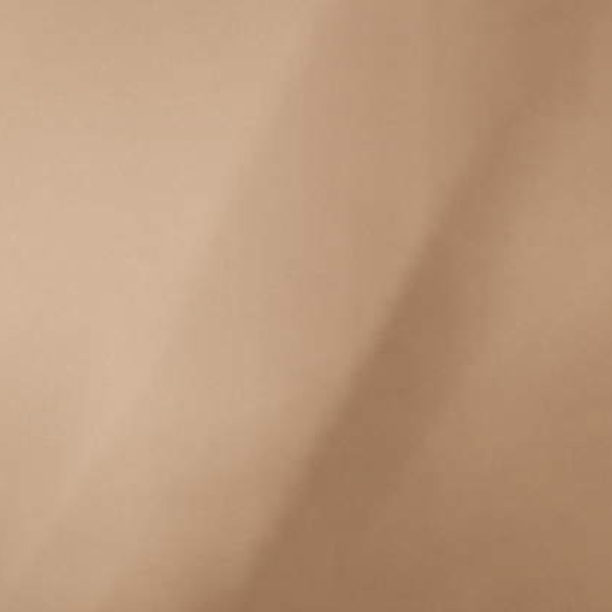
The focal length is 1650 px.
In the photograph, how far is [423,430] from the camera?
0.153 meters

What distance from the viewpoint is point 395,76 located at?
14.5 centimetres

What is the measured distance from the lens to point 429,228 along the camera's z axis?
0.487ft

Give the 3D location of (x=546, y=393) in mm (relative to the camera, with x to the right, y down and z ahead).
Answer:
(22, 8, 151)

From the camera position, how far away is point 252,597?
0.159m

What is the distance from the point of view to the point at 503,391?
0.497 feet

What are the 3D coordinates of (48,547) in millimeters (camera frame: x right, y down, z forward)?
(-24, 23, 160)

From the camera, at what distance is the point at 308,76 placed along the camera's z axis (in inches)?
5.76

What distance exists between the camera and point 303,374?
6.03 inches

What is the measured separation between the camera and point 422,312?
15.0 cm

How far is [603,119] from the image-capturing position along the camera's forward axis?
14.4 cm

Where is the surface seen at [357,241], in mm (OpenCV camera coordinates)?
(5, -6, 149)
